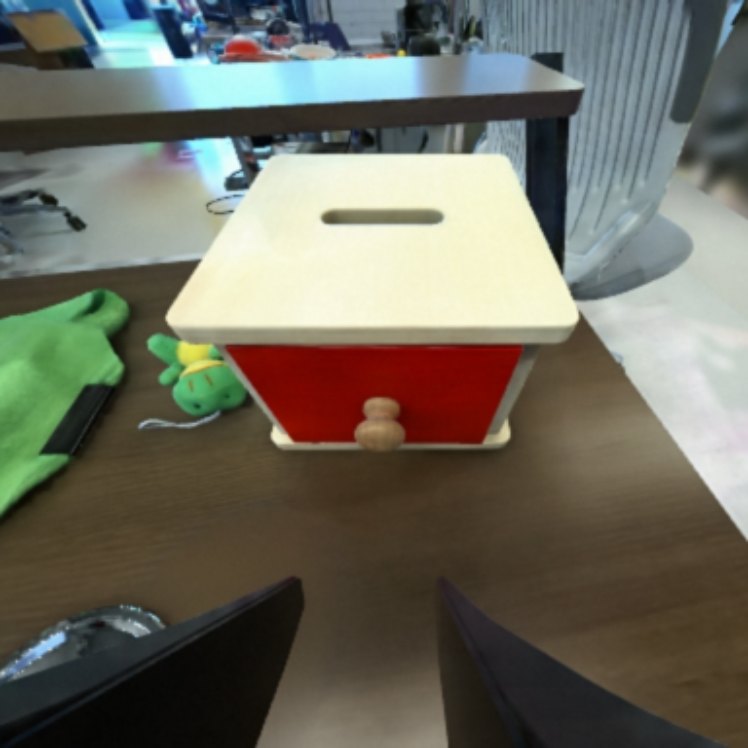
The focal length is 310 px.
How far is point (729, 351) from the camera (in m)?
1.191
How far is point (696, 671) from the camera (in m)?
0.137
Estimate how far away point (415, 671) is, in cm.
13.7
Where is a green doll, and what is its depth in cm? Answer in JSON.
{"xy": [201, 378], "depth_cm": 19.2}
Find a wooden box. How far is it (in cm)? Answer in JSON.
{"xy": [402, 246], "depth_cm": 13.6}
